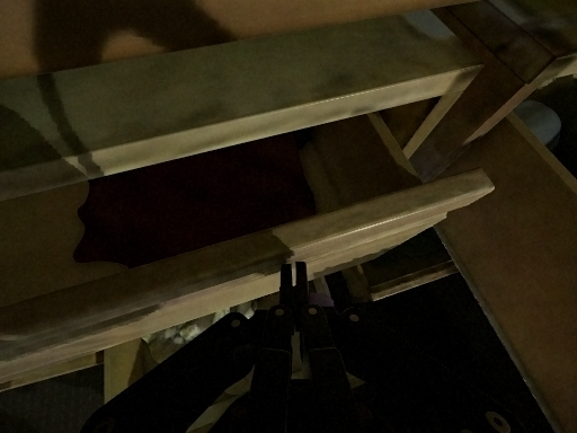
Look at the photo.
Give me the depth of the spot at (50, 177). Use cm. 12 cm.
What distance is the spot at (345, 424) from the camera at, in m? 0.06 m.
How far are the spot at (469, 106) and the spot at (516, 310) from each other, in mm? 220 mm.
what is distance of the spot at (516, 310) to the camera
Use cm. 24 cm.
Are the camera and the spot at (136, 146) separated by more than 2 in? Yes.
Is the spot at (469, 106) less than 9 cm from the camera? No.
